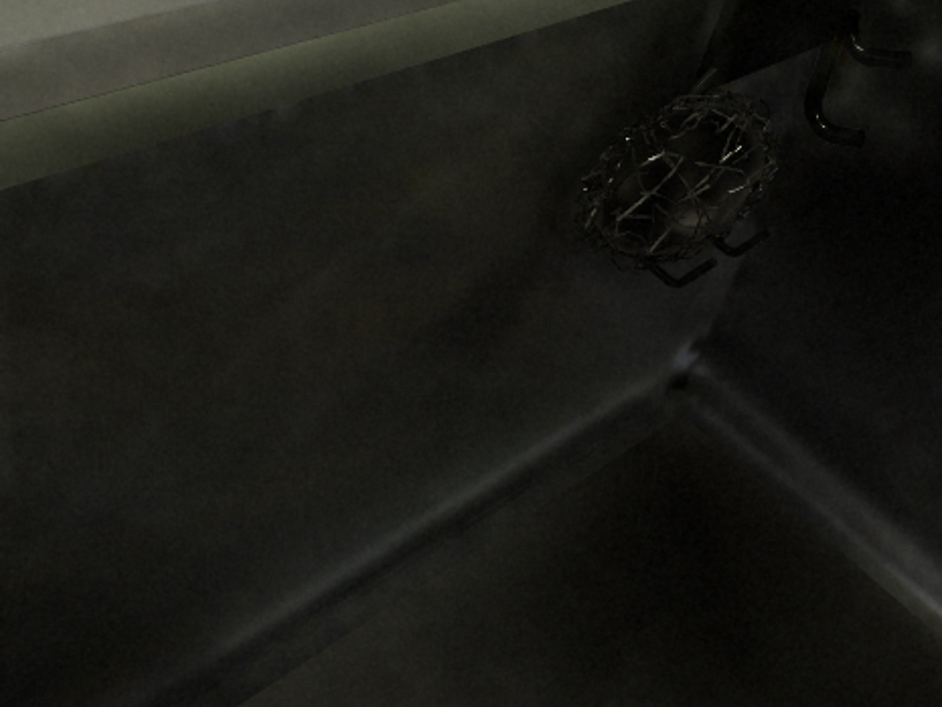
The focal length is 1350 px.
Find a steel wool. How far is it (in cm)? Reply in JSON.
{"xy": [673, 193], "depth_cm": 36.8}
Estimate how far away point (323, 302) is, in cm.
33.8
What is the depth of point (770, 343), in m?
0.548
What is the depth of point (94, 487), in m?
0.314
